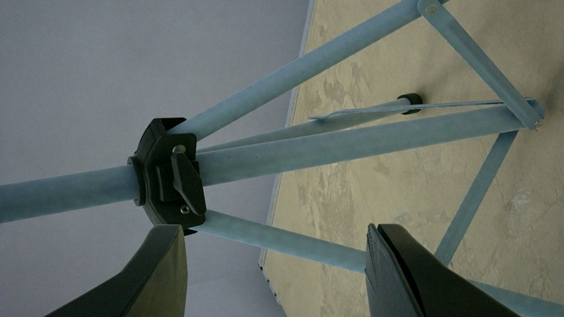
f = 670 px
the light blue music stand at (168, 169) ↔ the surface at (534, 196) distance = 29.7 cm
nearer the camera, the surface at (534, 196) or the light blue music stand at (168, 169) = the light blue music stand at (168, 169)
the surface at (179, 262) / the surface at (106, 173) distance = 22.9 cm
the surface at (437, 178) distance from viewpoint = 60.9 cm
